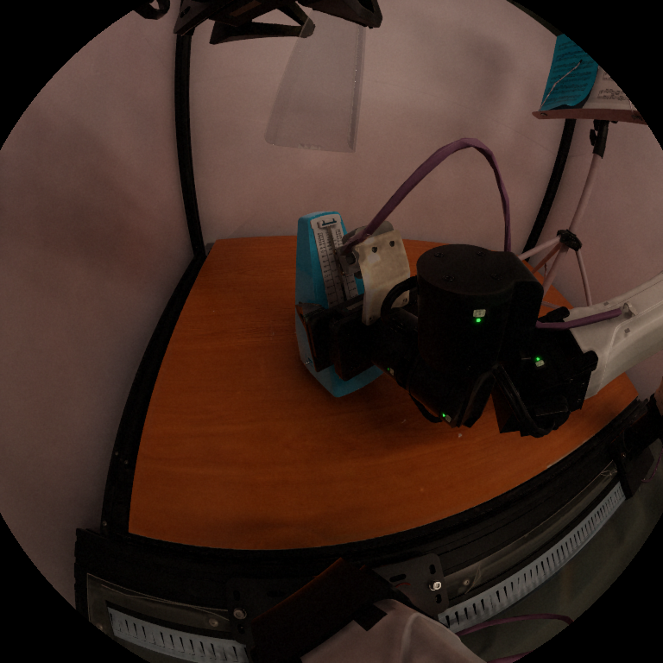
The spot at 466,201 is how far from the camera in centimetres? 68.7
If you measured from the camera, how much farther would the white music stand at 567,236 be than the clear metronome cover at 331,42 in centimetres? 24.6
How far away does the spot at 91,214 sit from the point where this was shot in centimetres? 23.2
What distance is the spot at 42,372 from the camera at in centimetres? 15.8
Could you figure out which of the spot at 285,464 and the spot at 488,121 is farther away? spot at 488,121
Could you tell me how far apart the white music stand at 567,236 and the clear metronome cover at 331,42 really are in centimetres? 54.1
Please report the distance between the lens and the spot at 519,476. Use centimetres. 24.9
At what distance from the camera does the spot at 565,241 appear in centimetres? 35.7
